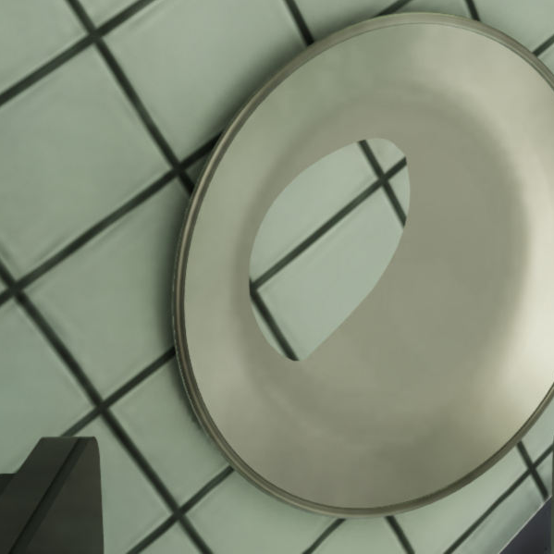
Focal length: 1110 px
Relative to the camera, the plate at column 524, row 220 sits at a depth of 319 mm.
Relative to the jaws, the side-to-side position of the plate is 57 mm to the right.
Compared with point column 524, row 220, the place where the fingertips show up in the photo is lower.
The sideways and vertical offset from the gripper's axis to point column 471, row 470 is 41 mm to the right and 61 mm down.
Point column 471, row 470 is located 171 mm from the end effector's fingertips.
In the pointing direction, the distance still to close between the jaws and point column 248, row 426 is 122 mm.
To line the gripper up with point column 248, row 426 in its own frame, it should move 20 mm to the left and 35 mm down.
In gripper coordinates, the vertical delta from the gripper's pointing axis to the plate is 8 mm up.
